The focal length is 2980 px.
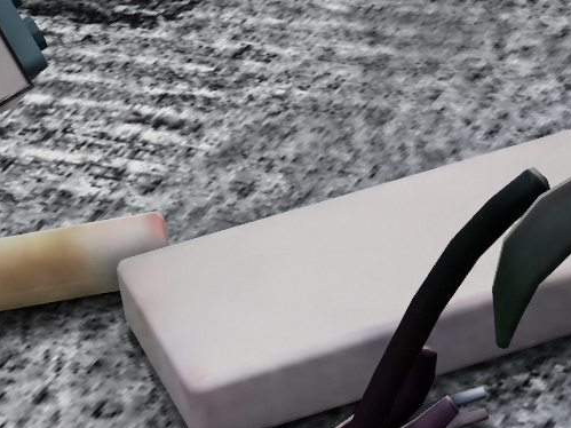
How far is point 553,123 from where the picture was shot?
22.13 inches

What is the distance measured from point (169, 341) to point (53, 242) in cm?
4.1

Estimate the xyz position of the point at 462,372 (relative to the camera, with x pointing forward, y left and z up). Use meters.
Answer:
(0.499, -0.030, -0.027)

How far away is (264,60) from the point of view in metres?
0.598

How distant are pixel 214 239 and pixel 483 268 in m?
0.049

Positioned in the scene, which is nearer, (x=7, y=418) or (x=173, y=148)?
(x=7, y=418)

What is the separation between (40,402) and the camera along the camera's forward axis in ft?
1.667

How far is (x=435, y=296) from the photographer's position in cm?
37.0

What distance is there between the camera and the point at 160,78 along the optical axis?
0.596 m

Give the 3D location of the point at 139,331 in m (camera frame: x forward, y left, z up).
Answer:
(0.512, 0.025, -0.020)

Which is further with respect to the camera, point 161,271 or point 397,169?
point 397,169

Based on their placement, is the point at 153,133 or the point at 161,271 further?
the point at 153,133

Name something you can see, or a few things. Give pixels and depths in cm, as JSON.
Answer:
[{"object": "cream stick", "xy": [6, 267], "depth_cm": 52.4}]

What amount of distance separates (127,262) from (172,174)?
51 mm

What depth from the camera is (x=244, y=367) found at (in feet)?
1.591

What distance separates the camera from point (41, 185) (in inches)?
22.31

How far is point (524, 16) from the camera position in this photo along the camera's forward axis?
0.601 m

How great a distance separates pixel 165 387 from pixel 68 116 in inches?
3.95
